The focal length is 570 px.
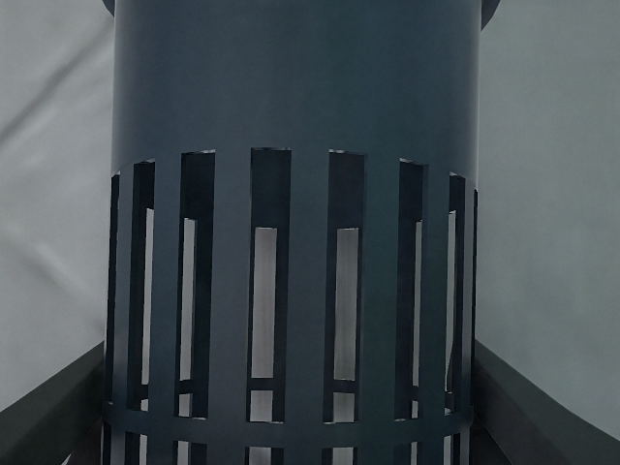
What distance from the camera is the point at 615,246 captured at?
16.8 centimetres

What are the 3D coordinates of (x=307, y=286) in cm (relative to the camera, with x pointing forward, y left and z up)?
(7.5, 0.0, -0.7)

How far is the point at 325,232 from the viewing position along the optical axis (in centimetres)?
7.6

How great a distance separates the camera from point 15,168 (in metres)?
0.17

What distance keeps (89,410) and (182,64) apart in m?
0.06

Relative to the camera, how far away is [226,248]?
0.251 ft

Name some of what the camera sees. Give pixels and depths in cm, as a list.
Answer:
- dark slotted pot (313, 167): 7.7 cm

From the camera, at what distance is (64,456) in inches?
3.33

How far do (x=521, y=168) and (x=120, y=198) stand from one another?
0.13 metres

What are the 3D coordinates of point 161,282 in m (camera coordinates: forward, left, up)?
(0.080, 0.021, -0.007)

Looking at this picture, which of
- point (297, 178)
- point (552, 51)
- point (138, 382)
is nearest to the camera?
point (297, 178)

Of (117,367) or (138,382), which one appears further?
(138,382)

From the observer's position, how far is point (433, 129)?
0.09 meters

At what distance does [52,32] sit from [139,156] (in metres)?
0.12

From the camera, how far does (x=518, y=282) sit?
16.6cm

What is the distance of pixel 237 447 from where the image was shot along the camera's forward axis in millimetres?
73

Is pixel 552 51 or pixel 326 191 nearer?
pixel 326 191

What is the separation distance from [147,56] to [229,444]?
5.7 centimetres
